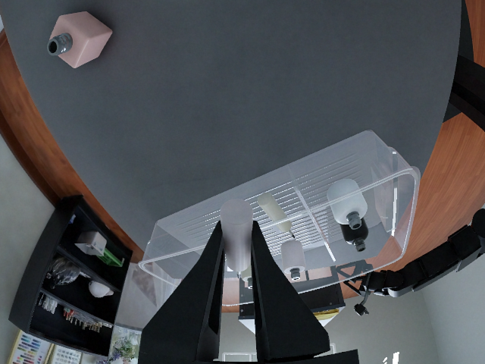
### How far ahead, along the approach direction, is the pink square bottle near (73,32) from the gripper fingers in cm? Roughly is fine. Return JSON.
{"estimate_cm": 5}

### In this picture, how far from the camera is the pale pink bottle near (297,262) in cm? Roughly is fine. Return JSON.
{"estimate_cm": 25}

